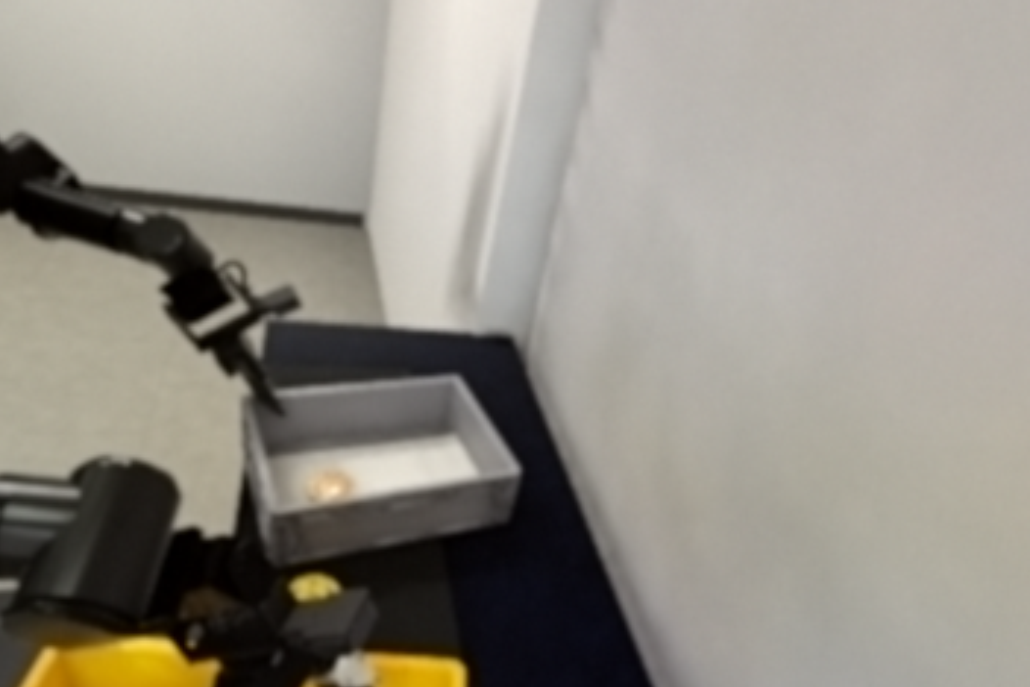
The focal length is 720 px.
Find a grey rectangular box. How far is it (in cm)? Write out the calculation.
Pixel: (330, 412)
Edge pixels: (249, 482), (495, 434)
Size in the image = √((495 − 249)² + (482 − 434)²) = 251 px
True size ≈ 41.2 cm
Distance = focal length × true size ÷ size in the image = 720 × 41.2 ÷ 251 = 118.2 cm
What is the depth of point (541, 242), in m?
1.701
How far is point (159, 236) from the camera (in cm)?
104.8
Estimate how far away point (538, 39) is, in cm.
144.4
